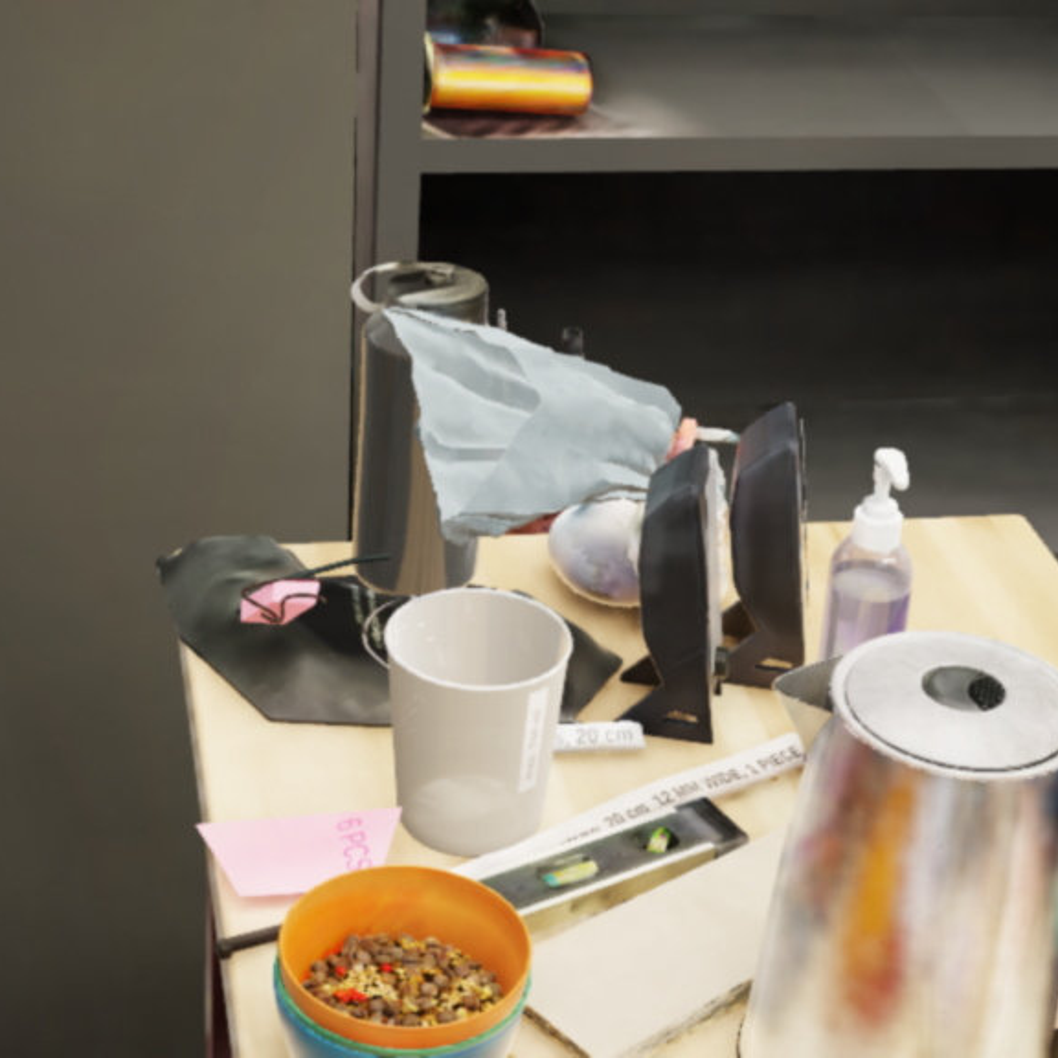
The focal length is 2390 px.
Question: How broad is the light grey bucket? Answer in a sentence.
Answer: The light grey bucket is approximately 0.09 meters in width.

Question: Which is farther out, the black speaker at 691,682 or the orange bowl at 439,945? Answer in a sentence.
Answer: Depth comparison of the black speaker at 691,682 and the orange bowl at 439,945: the farther is the black speaker.

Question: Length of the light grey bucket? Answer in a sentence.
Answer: The real-world length of the light grey bucket comes to approximately 0.14 meters.

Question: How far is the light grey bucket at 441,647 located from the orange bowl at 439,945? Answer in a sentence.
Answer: A string stretched from the light grey bucket at 441,647 to the orange bowl at 439,945 would measure 0.20 meters.

